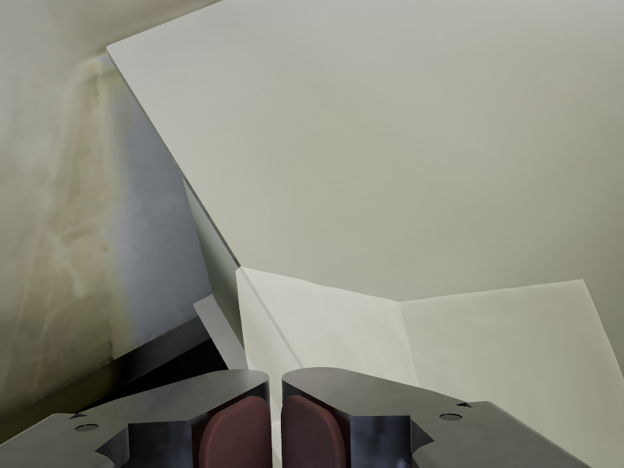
(1) Depth reading at the spot at pixel (205, 34) in cm?
Solution: 37.9
(2) Please report the distance between the lens and the spot at pixel (174, 56). (Unit: cm)
Solution: 37.0
(3) From the spot at pixel (205, 34), how far is the spot at pixel (373, 186) in cm?
Solution: 13.5
(4) Tell me the distance from the viewpoint to the spot at pixel (46, 190). (Unit: cm)
Solution: 45.3
(5) How far is the spot at pixel (381, 124) to the spot at pixel (548, 265) in cm?
Solution: 10.6
